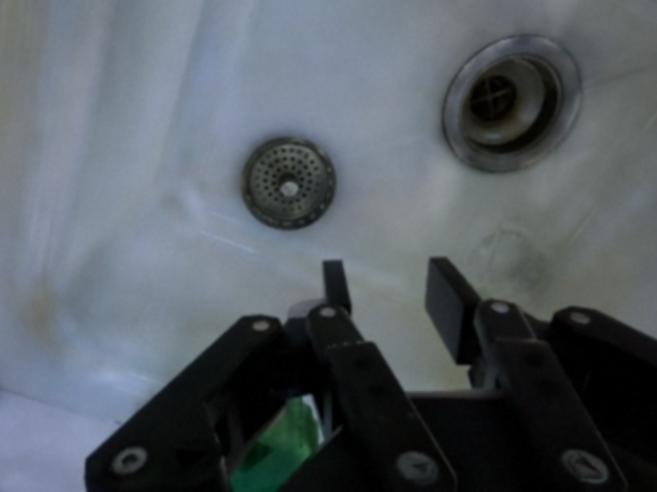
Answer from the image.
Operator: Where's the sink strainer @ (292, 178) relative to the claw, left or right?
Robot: Left, I think.
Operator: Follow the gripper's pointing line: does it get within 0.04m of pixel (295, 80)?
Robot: no
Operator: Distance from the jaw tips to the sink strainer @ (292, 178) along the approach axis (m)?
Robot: Around 0.24m to go.
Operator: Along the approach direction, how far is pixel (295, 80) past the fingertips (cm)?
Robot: 25cm.
